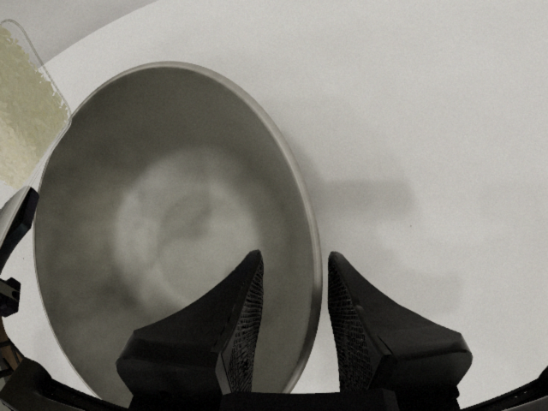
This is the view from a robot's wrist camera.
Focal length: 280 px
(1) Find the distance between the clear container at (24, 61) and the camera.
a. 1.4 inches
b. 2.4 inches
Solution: b
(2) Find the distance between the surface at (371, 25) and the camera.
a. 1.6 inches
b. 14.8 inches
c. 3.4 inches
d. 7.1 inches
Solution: d
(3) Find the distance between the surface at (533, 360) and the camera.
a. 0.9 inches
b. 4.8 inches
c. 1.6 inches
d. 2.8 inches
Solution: b
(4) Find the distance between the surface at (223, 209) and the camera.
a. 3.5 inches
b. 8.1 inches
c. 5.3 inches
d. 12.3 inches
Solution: b
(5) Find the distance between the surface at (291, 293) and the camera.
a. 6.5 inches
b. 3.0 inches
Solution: a
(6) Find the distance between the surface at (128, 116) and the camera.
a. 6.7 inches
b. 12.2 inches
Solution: a
